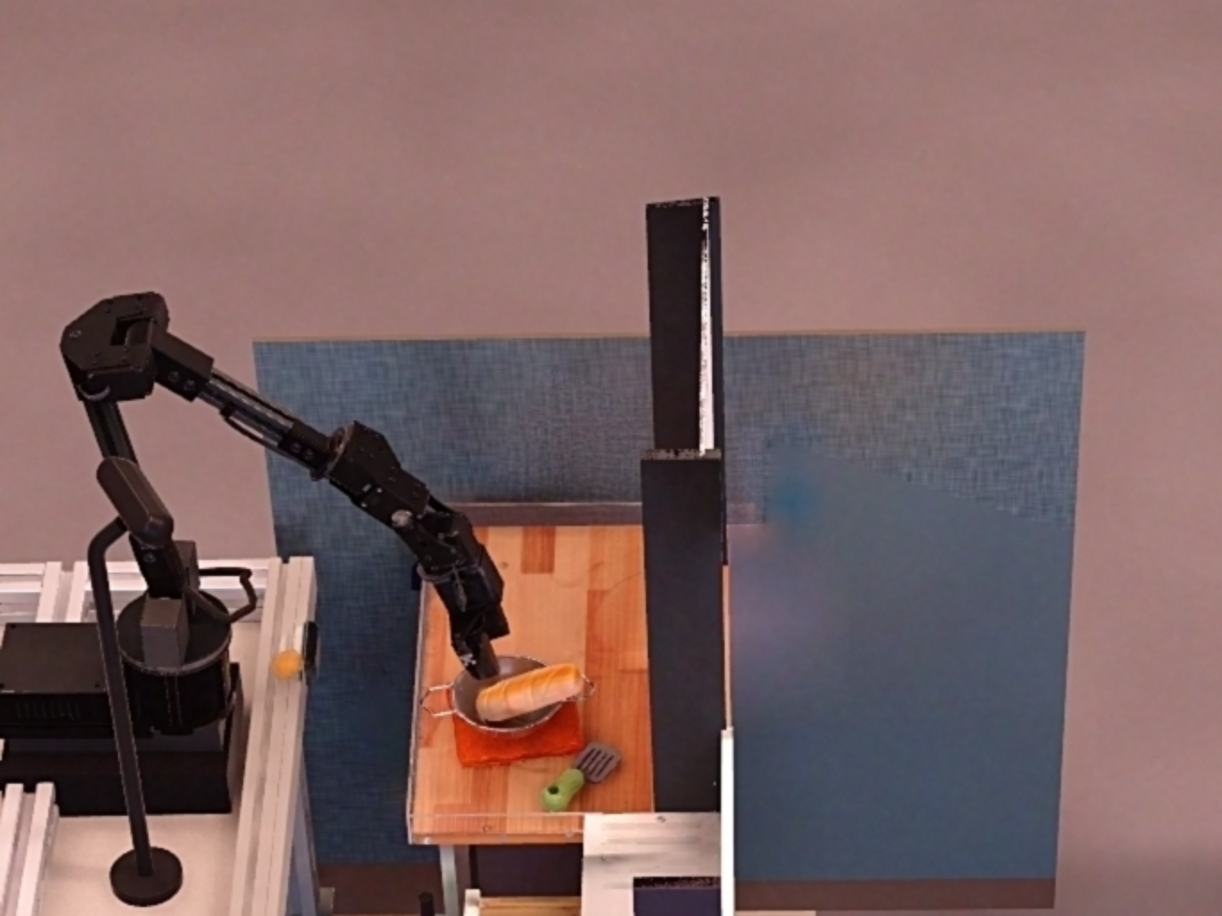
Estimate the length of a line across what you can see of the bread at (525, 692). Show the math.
True size ~ 9.5 cm
Endpoints: (477, 709), (581, 674)
Apparent size = sqrt((581 - 477)**2 + (709 - 674)**2) = 110 px
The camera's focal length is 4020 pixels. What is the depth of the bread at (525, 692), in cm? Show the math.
Distance = focal length * true size / apparent size = 4020 * 9.5 / 110 = 347.2 cm
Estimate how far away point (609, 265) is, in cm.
473.0
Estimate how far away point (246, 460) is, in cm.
447.4
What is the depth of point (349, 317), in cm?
466.6
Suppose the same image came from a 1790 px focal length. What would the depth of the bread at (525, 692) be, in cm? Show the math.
Distance = focal length * true size / apparent size = 1790 * 9.5 / 110 = 154.6 cm
